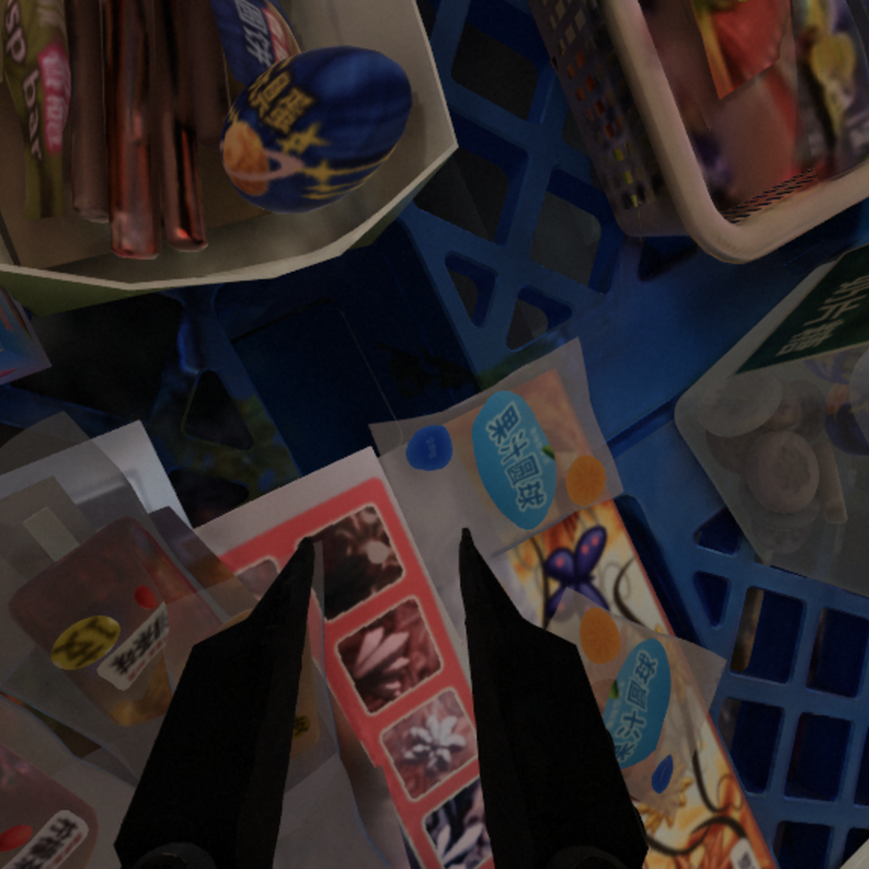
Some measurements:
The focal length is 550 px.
Going by the hand-eye camera, the hand must shift toward the blue toy egg at pixel (349, 100) up.
Relative to the gripper's fingertips, the basket at pixel (736, 242) is positioned 14cm right, 4cm up and 15cm forward.
Relative to the gripper, the blue toy egg at pixel (349, 100) is on the left.
The lateral correction needed for the point at (73, 77) is to the left.
Ignoring sideways offset, the blue toy egg at pixel (349, 100) is ahead of the fingertips along the tool axis by 11cm.
Taken left-right from the claw, the point at (276, 527) is located 4cm left.
Measured along the approach axis, the fingertips are short of the point at (73, 77) by 13cm.
